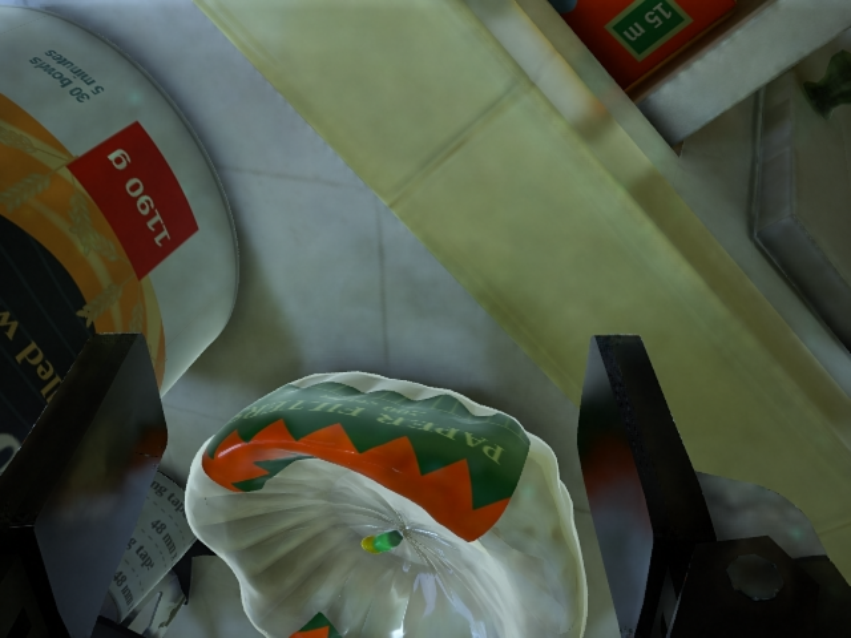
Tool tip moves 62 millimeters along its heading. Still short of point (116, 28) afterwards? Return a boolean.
True

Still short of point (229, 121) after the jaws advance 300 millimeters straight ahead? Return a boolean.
False

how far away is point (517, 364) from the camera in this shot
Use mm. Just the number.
242

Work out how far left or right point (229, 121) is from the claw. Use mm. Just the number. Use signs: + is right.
-48

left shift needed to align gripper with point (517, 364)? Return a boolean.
False

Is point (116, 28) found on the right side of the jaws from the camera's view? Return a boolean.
False

